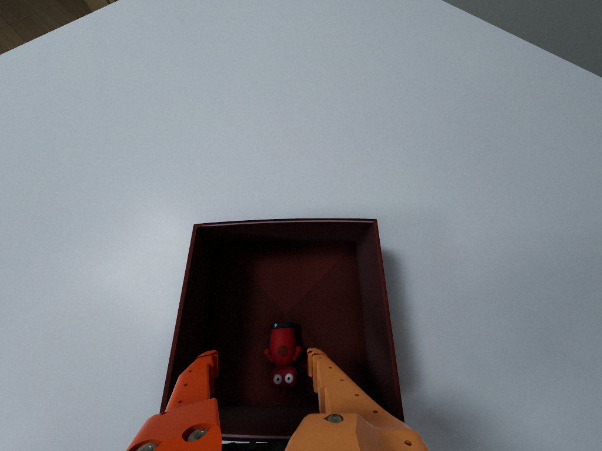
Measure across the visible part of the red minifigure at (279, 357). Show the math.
Real size ≈ 2.1 cm
Edges: (265, 355), (296, 360)
Size in the image = √((296 - 265)² + (360 - 355)²) = 31 px
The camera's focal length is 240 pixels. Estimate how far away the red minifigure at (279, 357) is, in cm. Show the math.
Depth = focal length × real size / size in the image = 240 × 2.1 / 31 = 16.3 cm
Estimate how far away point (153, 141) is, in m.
0.237
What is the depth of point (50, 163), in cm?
22.6
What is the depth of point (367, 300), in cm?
16.5
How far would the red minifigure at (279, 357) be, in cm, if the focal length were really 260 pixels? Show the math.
Depth = focal length × real size / size in the image = 260 × 2.1 / 31 = 17.6 cm
